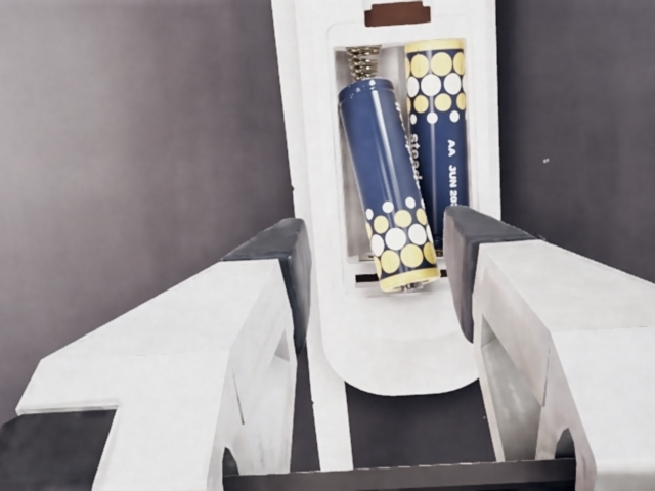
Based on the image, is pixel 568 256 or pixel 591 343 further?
pixel 568 256

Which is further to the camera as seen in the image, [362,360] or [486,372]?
[362,360]

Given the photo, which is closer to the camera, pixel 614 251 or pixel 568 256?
pixel 568 256

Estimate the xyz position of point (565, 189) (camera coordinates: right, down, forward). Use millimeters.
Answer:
(63, -15, 199)

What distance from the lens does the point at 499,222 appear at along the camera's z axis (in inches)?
5.91

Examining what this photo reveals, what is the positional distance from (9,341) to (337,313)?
94 millimetres

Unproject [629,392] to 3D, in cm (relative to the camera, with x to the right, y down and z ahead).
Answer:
(3.4, 1.7, 8.6)

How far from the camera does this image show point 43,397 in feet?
0.299

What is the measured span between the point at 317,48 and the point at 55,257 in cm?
9.2

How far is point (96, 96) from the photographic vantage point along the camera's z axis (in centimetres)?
19.9

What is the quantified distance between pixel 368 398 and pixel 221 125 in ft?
0.276

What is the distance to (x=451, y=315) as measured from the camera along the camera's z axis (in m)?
0.185

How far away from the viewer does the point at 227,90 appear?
0.648ft

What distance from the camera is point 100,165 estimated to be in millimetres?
202

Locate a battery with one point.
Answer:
[400, 253]

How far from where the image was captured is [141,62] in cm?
19.7

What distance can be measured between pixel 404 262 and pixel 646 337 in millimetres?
82

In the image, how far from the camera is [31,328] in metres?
0.210
